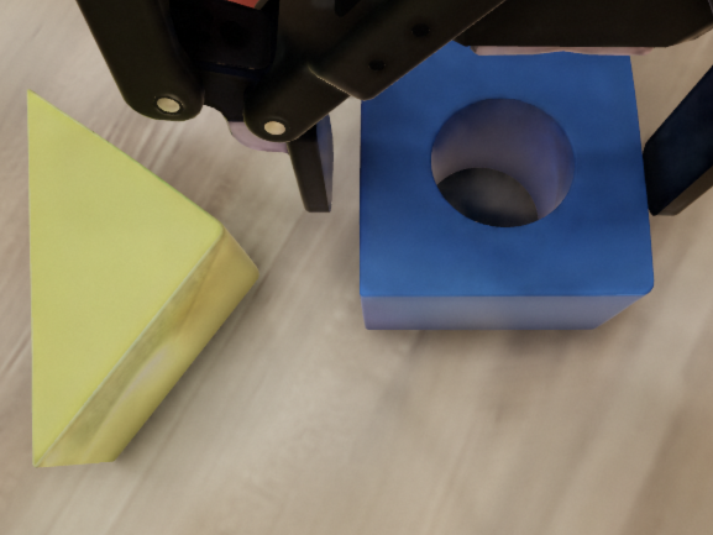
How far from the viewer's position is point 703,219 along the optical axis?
182 mm

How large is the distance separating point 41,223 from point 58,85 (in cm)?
8.5

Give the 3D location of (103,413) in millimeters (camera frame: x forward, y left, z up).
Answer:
(142, 65, -39)

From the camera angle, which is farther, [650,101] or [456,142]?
[650,101]

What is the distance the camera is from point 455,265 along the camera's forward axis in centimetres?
14.1

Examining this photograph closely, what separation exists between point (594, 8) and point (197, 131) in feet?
0.49

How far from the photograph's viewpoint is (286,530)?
15.6cm

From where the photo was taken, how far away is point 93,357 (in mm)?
137

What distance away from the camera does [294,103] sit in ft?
0.34

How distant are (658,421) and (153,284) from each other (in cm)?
15.0

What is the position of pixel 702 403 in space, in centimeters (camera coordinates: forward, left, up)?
(16.2, -10.7, -4.3)

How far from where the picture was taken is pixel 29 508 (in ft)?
0.53

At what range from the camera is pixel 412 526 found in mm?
155

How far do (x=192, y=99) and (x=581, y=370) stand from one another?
133 mm

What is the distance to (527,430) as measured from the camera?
6.38 inches

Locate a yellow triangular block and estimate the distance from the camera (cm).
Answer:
[167,284], 14.2 cm
